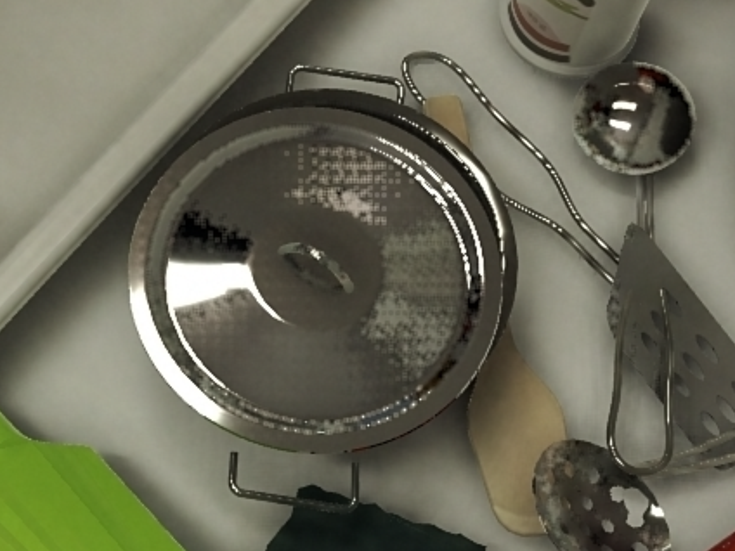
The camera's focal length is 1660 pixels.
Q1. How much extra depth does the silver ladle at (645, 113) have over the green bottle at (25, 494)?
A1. Around 65 mm.

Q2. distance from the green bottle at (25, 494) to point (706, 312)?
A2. Around 200 mm.

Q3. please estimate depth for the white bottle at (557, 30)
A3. Around 496 mm.

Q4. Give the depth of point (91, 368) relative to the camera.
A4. Around 466 mm.

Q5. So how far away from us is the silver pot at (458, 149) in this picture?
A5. Around 461 mm.

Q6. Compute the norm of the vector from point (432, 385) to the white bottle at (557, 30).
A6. Around 126 mm.

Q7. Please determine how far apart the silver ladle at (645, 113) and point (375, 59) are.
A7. Around 83 mm.

